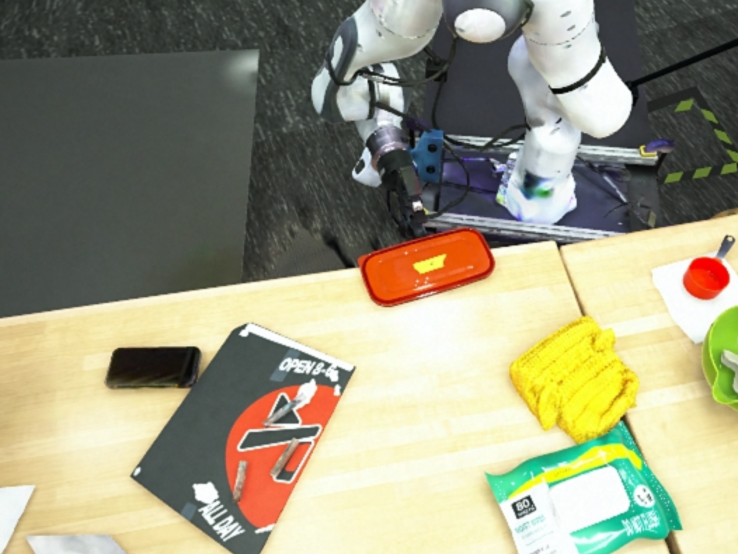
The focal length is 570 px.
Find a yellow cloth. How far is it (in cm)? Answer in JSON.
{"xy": [580, 372], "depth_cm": 90.1}
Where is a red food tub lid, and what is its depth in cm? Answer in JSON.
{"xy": [463, 257], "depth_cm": 103.0}
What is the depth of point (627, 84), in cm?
151.1
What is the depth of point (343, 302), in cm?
98.5
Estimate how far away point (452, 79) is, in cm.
157.4
